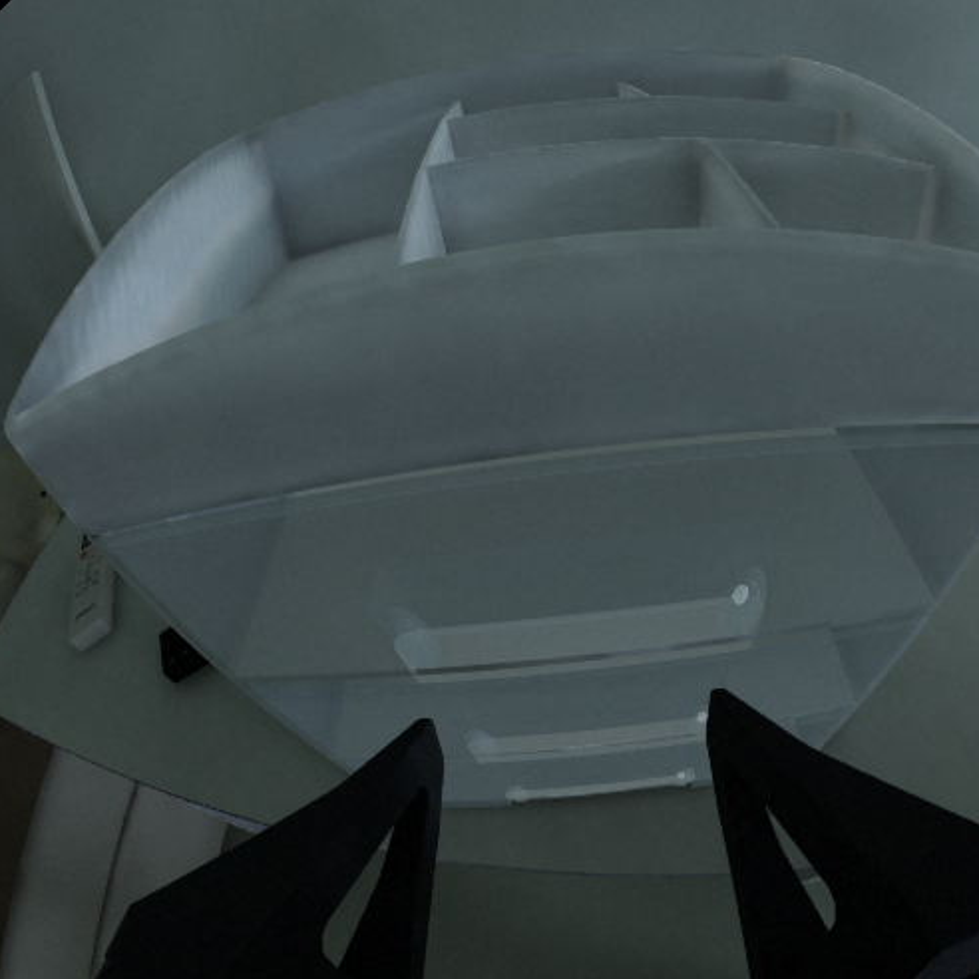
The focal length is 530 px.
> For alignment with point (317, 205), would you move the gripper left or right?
The answer is left.
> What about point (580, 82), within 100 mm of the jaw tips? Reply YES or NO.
NO
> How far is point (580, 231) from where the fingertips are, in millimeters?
About 108 mm straight-line.
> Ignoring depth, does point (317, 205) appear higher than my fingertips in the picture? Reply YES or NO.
YES.
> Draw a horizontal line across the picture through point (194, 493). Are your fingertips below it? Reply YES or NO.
YES.
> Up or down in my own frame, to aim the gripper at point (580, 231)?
Shift up.
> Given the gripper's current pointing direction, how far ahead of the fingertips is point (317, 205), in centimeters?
Around 12.3 cm to go.
